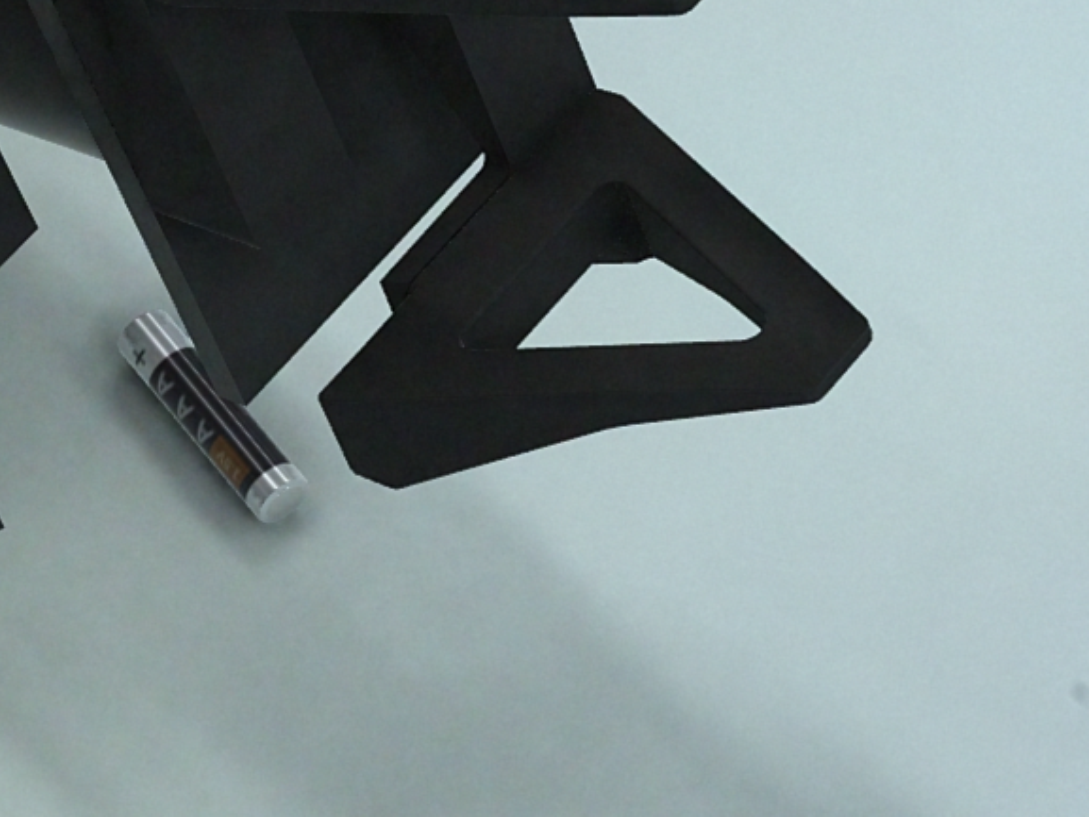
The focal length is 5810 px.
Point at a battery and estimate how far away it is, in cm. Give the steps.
Position in the image: (212, 421)
Opposite edges: (133, 321), (292, 511)
Size in pixels = √((292 - 133)² + (511 - 321)²) = 248 px
Real size ≈ 4.4 cm
Distance = focal length × real size / size in pixels = 5810 × 4.4 / 248 = 103.1 cm
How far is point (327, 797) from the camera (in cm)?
95.0
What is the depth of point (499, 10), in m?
0.76
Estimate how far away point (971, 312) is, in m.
1.01
